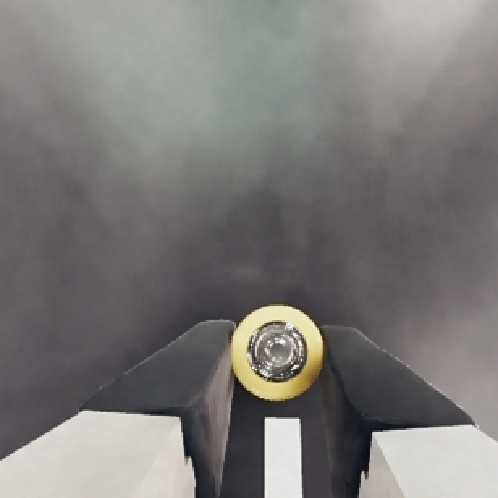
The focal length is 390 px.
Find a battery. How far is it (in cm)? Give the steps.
Location: (290, 346)
Edge pixels: (277, 305), (277, 399)
Span in the image = 399 - 305 = 94 px
Actual span ≈ 1.4 cm
Distance from the camera = focal length · actual span / span in the image = 390 · 1.4 / 94 = 5.8 cm
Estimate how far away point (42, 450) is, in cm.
3.4
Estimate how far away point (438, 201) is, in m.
0.123
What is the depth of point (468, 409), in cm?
10.4
